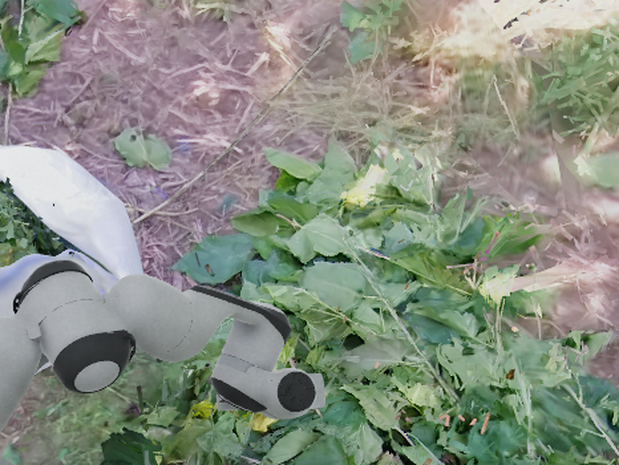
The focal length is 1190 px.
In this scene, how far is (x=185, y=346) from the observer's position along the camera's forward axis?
1837 mm

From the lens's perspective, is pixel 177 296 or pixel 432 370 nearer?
pixel 177 296

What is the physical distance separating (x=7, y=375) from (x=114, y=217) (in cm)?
58.3

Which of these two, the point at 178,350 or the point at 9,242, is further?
the point at 9,242

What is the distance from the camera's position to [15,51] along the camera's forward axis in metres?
2.973

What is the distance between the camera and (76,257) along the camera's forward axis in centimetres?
213.0

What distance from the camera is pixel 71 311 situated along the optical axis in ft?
5.630

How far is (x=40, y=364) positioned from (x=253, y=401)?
1.343 ft

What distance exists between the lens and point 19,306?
5.793 ft

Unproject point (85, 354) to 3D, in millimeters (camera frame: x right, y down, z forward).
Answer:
(-315, 171, 1678)

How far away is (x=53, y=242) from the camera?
223.2 centimetres

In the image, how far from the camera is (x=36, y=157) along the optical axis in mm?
2217

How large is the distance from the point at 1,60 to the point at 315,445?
140.3 centimetres

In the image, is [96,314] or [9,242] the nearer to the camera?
[96,314]

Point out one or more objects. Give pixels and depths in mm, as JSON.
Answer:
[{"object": "broad dark green leaf", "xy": [319, 456], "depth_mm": 2210}, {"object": "small green leafy branch", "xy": [20, 52], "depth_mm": 2969}, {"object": "single green leaf", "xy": [157, 158], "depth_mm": 2851}]

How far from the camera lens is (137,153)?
285.5cm

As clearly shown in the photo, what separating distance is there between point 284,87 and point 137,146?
42.6cm

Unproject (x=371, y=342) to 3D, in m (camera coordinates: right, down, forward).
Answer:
(0.123, 0.219, 2.364)
